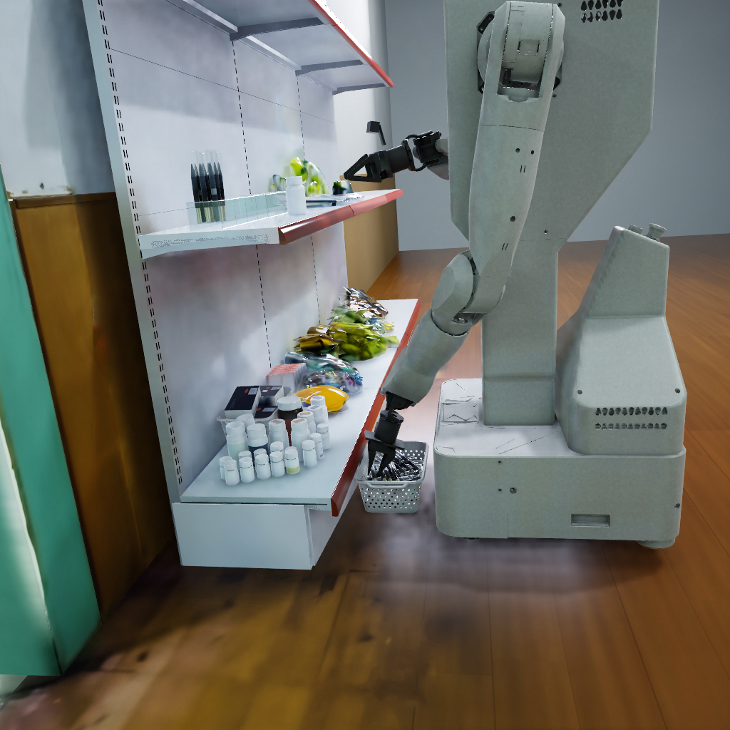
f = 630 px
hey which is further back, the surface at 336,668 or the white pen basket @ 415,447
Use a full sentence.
In this photo, of the surface at 336,668 and the white pen basket @ 415,447, the more distant one is the white pen basket @ 415,447.
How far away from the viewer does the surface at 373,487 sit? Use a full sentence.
The surface at 373,487 has a depth from the camera of 1.5m.
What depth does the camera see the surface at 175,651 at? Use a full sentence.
From the viewpoint of this photo, the surface at 175,651 is 1.2m away.
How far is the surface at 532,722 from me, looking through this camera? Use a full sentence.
The photo places the surface at 532,722 at a depth of 1.0m.
